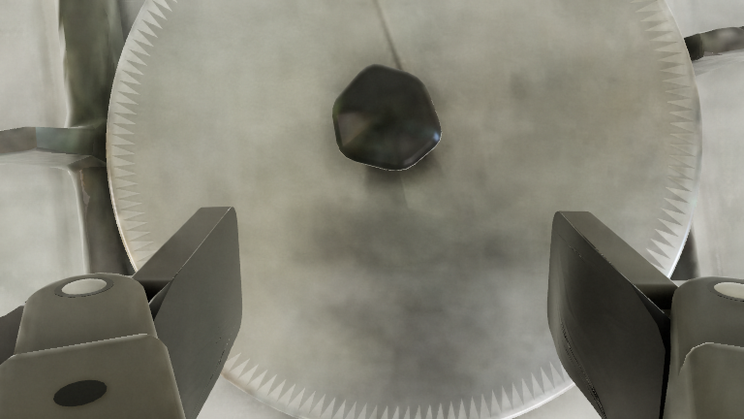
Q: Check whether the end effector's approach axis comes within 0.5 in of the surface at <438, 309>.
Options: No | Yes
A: No
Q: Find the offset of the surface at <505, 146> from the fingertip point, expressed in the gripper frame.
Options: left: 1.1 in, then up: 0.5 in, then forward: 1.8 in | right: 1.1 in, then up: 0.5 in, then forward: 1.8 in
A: right: 1.1 in, then up: 0.5 in, then forward: 1.8 in
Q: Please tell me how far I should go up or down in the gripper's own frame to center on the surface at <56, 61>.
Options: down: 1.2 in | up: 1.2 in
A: up: 1.2 in
